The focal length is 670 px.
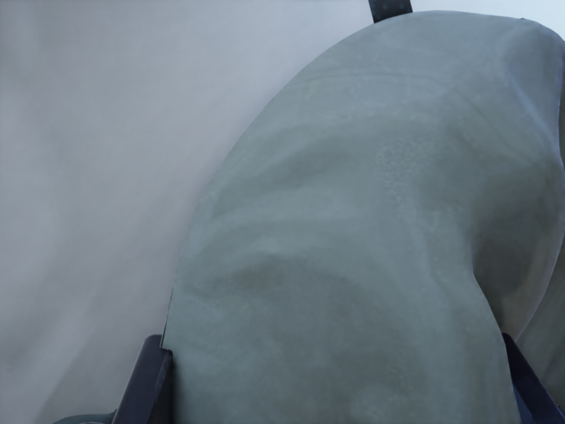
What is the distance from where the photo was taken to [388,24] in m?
0.174

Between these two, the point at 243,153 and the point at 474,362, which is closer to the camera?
the point at 474,362

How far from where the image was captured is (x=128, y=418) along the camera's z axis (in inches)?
4.26

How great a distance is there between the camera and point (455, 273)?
0.111 m

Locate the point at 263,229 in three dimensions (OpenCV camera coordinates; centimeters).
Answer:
(-0.4, 0.3, 13.0)

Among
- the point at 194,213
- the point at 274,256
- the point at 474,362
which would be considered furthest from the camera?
the point at 194,213

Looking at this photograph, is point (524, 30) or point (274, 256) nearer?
point (274, 256)

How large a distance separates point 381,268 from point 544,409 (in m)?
0.035

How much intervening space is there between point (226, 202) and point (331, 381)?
0.148ft

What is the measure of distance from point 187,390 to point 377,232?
0.153 ft

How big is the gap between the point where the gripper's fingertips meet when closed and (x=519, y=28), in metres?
0.090

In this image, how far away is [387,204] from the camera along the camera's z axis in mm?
117

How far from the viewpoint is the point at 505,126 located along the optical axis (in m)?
0.126

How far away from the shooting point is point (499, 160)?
121mm

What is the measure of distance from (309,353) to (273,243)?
22 mm

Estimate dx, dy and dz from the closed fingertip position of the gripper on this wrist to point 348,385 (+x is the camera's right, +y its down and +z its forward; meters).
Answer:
(0.002, -0.004, -0.035)

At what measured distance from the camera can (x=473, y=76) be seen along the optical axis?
13.2 centimetres

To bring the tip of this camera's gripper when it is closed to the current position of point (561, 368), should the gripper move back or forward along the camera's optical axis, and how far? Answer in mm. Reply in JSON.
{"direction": "forward", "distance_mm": 40}

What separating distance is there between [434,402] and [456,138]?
4.7 centimetres

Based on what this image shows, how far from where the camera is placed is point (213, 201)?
0.144 meters

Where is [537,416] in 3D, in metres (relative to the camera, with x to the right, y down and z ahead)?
(0.041, 0.033, 0.109)

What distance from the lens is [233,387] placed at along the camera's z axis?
124mm

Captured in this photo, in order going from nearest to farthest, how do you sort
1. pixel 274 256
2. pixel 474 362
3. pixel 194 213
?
pixel 474 362
pixel 274 256
pixel 194 213

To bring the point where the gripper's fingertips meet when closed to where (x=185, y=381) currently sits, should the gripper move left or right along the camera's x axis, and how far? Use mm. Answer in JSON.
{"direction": "left", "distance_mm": 28}

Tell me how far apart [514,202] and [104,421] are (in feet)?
0.266

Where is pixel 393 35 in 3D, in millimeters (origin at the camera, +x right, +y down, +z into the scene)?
(27, -43, 162)
